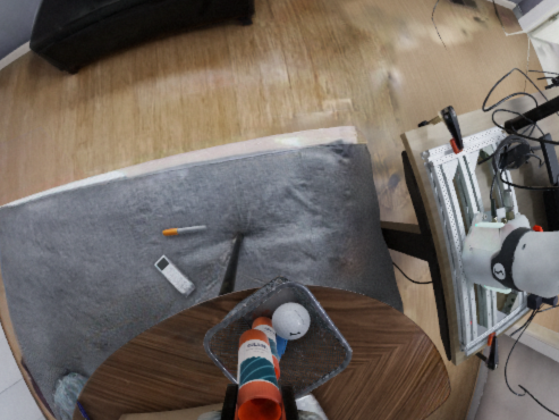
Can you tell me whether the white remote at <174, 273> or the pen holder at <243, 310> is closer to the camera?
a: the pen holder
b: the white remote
a
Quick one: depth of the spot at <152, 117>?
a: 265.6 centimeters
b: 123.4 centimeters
b
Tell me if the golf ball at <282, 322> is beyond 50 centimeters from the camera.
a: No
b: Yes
a
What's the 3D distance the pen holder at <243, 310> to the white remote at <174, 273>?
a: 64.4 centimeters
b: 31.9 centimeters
a
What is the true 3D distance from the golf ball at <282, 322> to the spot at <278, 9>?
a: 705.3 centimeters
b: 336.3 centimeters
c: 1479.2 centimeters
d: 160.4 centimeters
d
